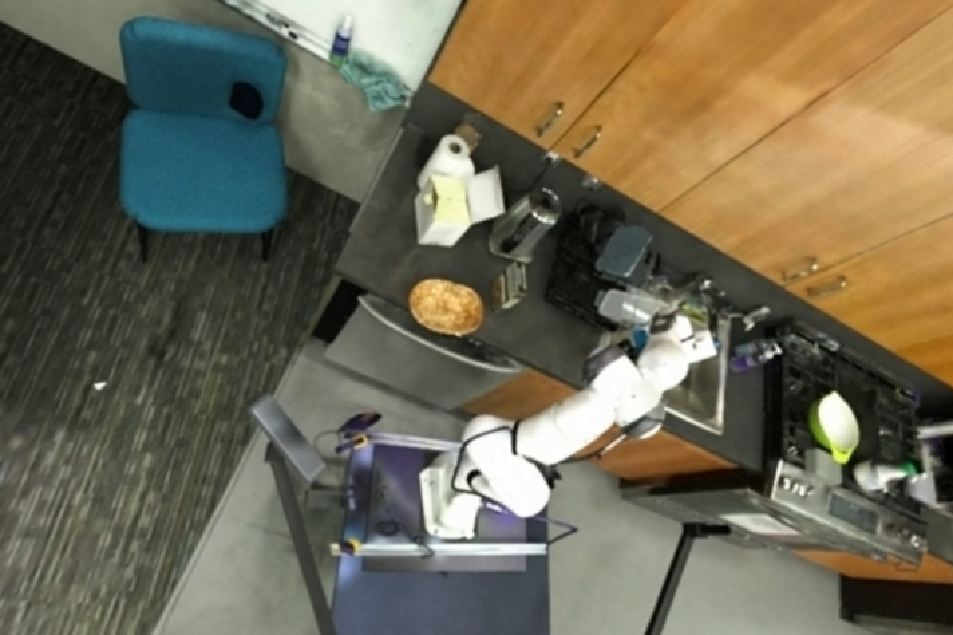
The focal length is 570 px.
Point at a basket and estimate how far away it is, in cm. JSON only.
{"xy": [462, 324], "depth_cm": 170.4}
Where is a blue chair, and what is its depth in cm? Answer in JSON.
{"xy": [205, 176], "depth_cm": 197.6}
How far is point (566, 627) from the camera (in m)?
2.38
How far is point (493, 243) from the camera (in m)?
1.87
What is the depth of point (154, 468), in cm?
197.2
